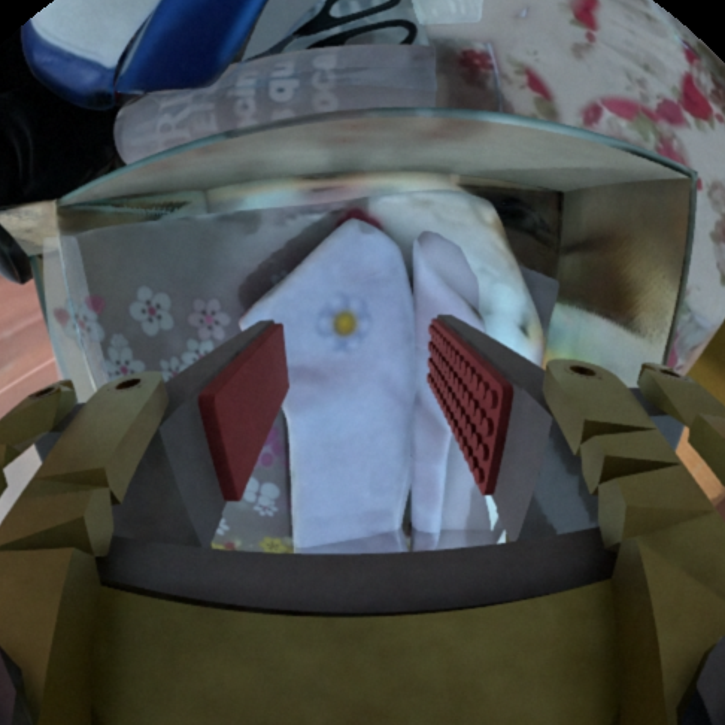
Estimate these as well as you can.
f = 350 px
The translucent strip or the point at (x=610, y=299) — which is the hand nearer to?
A. the translucent strip
B. the point at (x=610, y=299)
B
If the hand keeps moving straight where it points, how far until the fingertips are level with the black scissors near (x=330, y=21)?
A. 7.0 cm
B. 10.9 cm
B
Must the end effector translate rightward to align with the black scissors near (x=330, y=21)?
A. No
B. Yes
A
